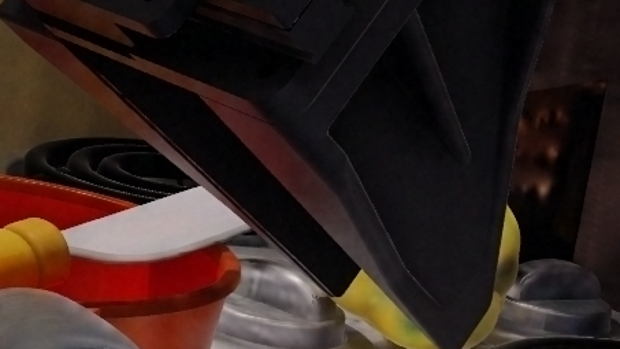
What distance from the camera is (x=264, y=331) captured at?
399mm

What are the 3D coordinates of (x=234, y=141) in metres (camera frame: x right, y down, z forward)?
(-0.013, -0.005, 0.280)

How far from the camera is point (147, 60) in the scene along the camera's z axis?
0.23m

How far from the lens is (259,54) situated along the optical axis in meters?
0.22

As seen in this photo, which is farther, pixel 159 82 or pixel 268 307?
pixel 268 307

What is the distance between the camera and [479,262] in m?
0.28

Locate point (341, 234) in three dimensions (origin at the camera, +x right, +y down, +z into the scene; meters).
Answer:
(0.005, 0.009, 0.250)

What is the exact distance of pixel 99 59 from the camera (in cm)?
26.2

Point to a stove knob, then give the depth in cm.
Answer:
[572,299], 47.4 cm

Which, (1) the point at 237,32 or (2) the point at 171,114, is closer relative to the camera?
(1) the point at 237,32

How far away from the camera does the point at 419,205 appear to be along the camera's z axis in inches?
10.31

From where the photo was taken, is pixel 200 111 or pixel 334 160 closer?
pixel 334 160

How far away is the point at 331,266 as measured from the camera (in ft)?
0.99

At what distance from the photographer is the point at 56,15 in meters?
0.25

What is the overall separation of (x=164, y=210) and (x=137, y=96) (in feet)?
0.18

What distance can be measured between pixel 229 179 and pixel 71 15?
1.96 inches

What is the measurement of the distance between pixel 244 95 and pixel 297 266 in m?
0.09

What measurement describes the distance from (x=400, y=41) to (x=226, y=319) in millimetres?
181
